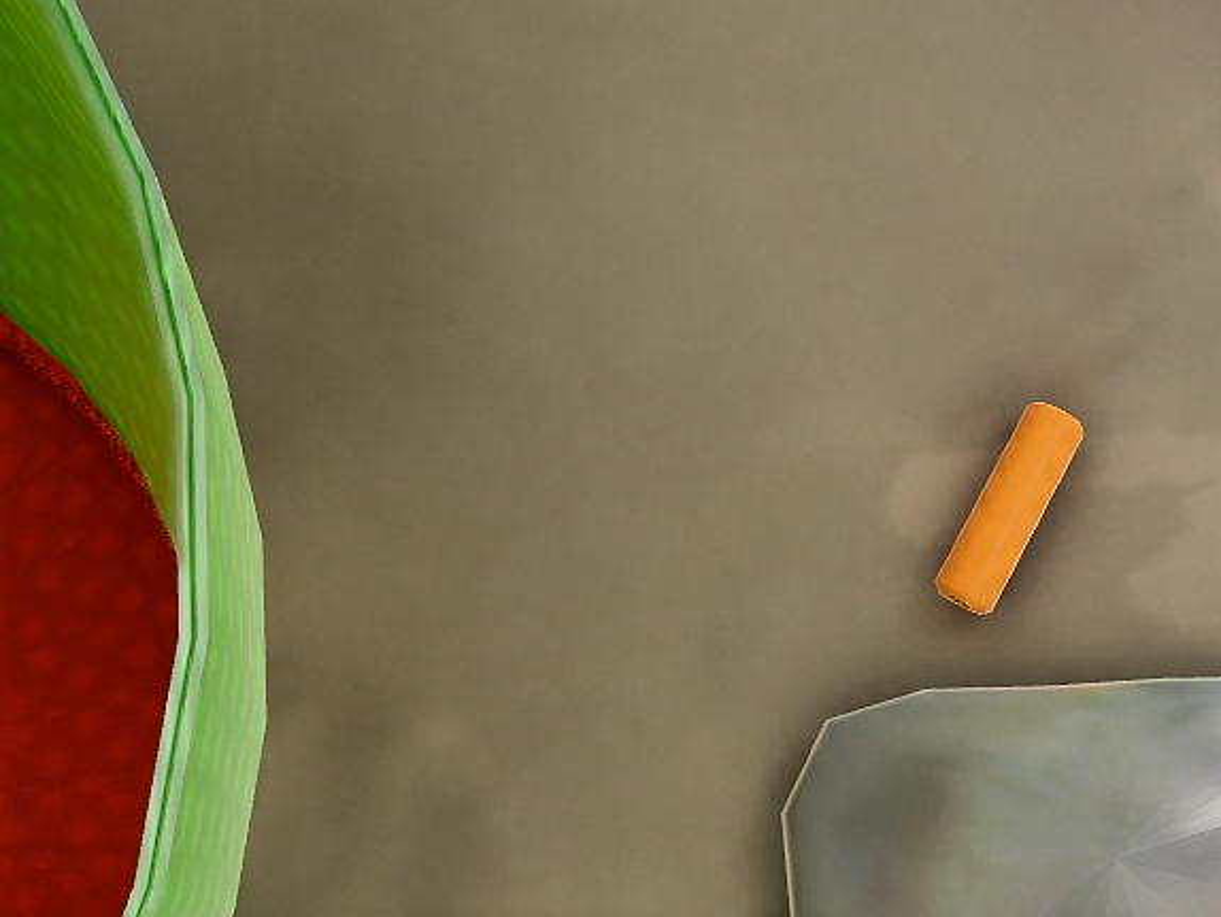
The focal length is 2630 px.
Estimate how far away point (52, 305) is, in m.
0.51
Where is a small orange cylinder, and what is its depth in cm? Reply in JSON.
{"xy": [998, 547], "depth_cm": 52.2}
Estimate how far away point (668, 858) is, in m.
0.53
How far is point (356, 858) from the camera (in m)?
0.53
